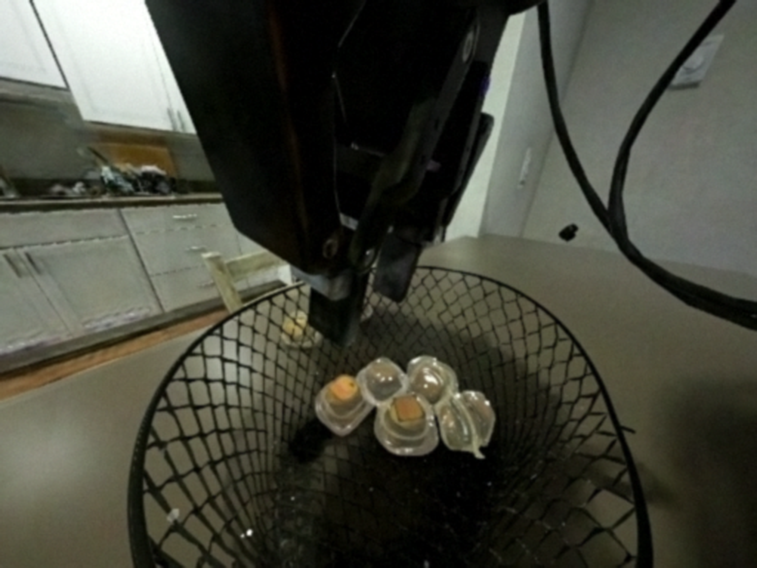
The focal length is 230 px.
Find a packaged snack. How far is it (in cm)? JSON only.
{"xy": [348, 395], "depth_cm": 16.5}
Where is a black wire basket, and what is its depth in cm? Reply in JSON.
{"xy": [141, 543], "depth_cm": 4.4}
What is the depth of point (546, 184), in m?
1.168
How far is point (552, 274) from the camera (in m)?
0.491
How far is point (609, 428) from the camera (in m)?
0.182
